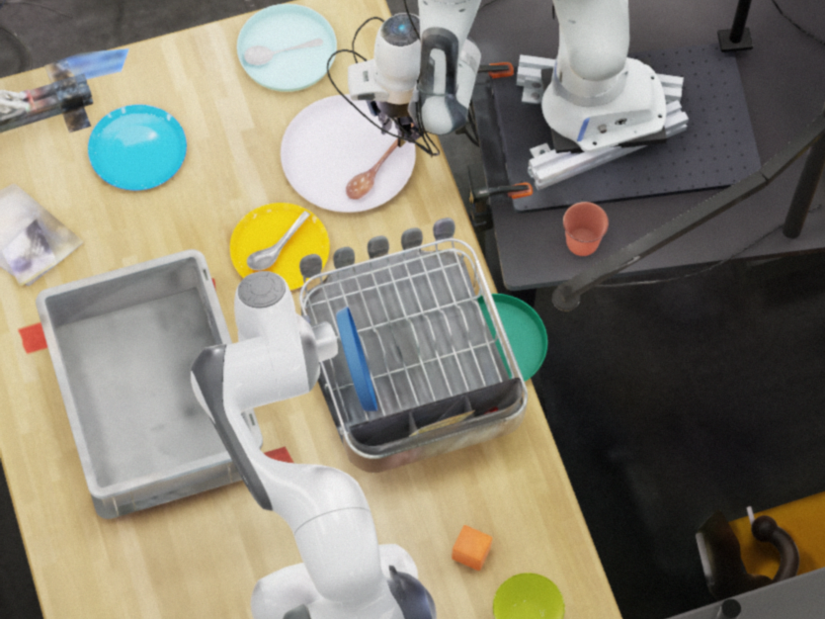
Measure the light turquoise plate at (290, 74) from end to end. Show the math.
Real size ≈ 18.5 cm
Edge pixels: (237, 47), (336, 47)
Size in pixels = 336 - 237 = 99 px
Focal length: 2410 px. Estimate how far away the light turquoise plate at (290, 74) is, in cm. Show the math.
Distance from the camera = focal length × real size / size in pixels = 2410 × 18.5 / 99 = 450.4 cm
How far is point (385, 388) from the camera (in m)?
4.157
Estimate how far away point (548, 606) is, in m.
4.018
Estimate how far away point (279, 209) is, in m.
4.330
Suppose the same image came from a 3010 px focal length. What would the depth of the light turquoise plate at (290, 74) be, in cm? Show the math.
Distance from the camera = focal length × real size / size in pixels = 3010 × 18.5 / 99 = 562.5 cm
